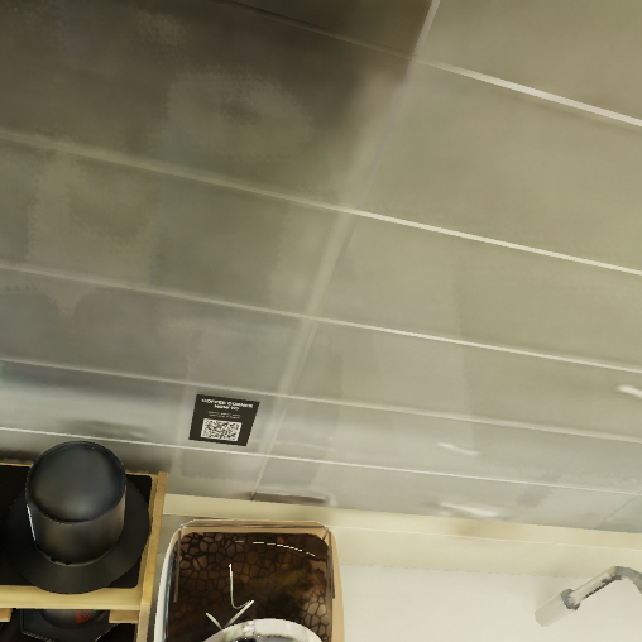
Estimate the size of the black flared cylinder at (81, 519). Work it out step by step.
Physical span ≈ 11.6 cm
Opposite edges: (45, 590), (115, 455)
Apparent span = √((115 − 45)² + (590 − 455)²) = 152 px
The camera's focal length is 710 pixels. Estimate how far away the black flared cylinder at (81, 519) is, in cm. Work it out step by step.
Depth = focal length × physical span / apparent span = 710 × 11.6 / 152 = 54.2 cm
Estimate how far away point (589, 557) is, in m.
0.864
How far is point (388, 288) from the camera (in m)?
0.476
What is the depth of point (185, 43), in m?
0.329
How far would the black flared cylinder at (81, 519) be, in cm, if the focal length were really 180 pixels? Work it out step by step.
Depth = focal length × physical span / apparent span = 180 × 11.6 / 152 = 13.7 cm
